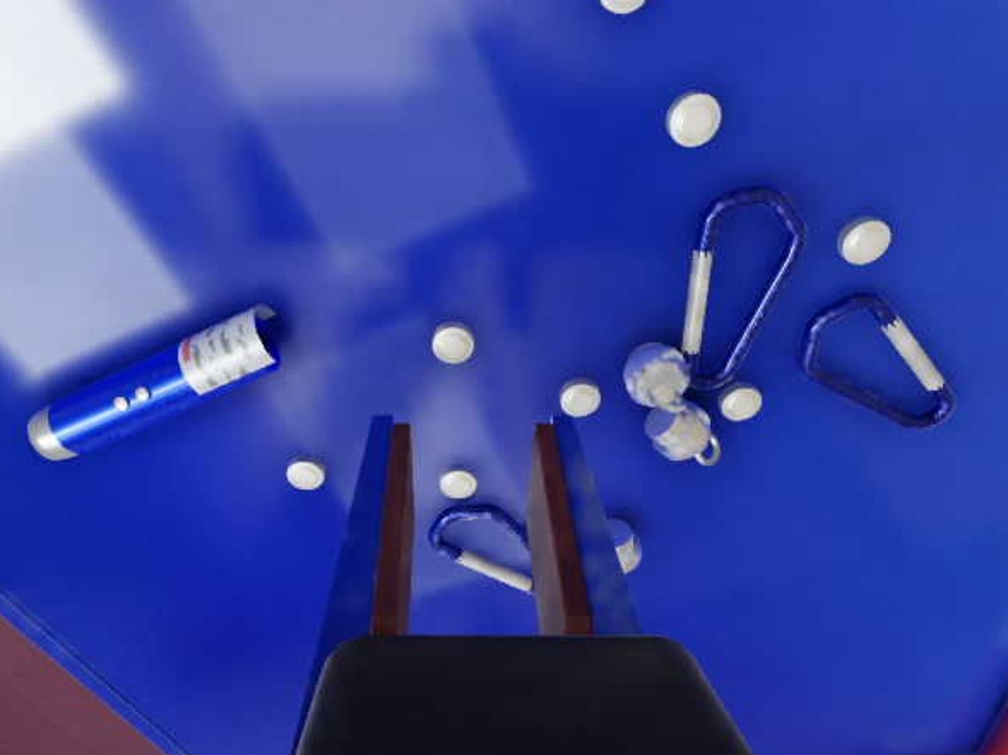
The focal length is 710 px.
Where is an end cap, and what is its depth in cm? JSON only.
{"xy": [646, 377], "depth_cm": 14.8}
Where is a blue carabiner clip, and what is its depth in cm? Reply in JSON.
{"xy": [815, 374], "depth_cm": 15.5}
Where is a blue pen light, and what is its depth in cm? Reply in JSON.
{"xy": [69, 433], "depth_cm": 15.3}
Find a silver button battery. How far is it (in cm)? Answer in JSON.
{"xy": [861, 249], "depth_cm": 13.8}
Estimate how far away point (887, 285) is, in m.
0.15
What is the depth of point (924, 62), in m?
0.12
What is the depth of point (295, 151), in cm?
13.1
